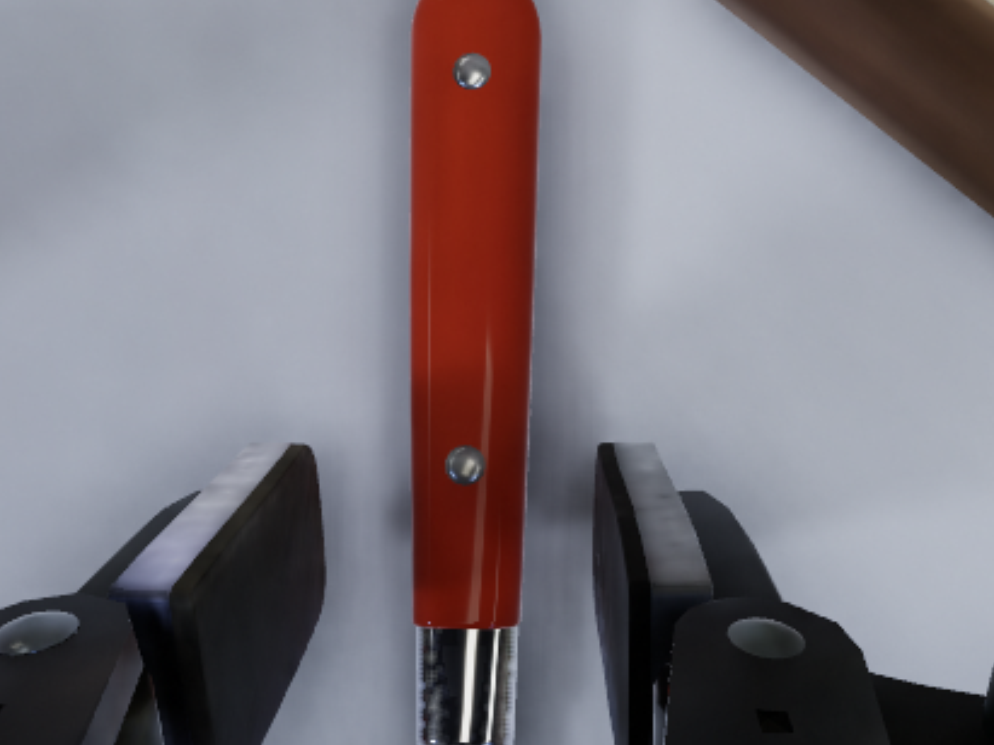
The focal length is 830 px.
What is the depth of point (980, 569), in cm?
11.2
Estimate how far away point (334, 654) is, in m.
0.111
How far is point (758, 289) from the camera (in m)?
0.116
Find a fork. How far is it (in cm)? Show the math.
Pixel: (477, 591)
Edges: (411, 426), (529, 429)
Size in pixels = sqrt((529 - 411)^2 + (429 - 426)^2) = 118 px
True size ≈ 1.5 cm
Distance = focal length * true size / size in pixels = 830 * 1.5 / 118 = 10.6 cm
